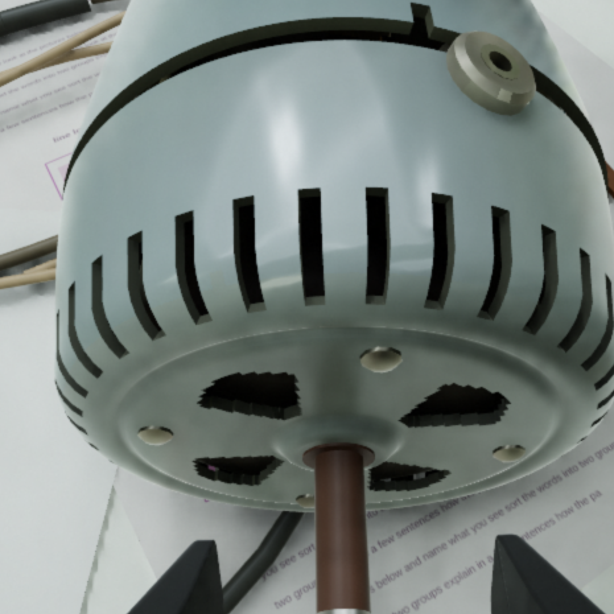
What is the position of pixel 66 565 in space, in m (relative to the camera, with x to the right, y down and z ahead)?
(-0.054, 0.058, 0.165)

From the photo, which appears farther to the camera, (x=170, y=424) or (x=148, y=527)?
(x=148, y=527)

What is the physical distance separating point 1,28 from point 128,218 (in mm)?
195

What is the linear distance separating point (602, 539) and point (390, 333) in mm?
98

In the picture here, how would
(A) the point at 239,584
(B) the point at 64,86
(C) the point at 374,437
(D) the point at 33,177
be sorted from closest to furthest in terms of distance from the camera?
(C) the point at 374,437
(A) the point at 239,584
(D) the point at 33,177
(B) the point at 64,86

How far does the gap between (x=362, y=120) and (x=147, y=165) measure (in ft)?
0.10

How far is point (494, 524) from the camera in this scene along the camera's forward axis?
16.4cm

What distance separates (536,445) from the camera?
0.13 m

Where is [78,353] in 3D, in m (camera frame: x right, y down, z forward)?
(-0.033, 0.007, 0.106)

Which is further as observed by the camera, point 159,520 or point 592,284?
point 159,520

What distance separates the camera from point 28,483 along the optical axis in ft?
0.58

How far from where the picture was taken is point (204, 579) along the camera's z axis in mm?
94

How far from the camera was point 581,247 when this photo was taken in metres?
0.10

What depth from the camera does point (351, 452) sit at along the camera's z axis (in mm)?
119

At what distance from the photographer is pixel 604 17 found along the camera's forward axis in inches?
9.84

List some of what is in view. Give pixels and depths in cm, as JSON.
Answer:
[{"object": "grey fan motor", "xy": [242, 211], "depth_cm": 10.8}, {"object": "beige power cord", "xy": [97, 31], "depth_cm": 23.6}]

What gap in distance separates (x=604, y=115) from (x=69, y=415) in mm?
183

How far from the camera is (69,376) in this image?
0.366 ft
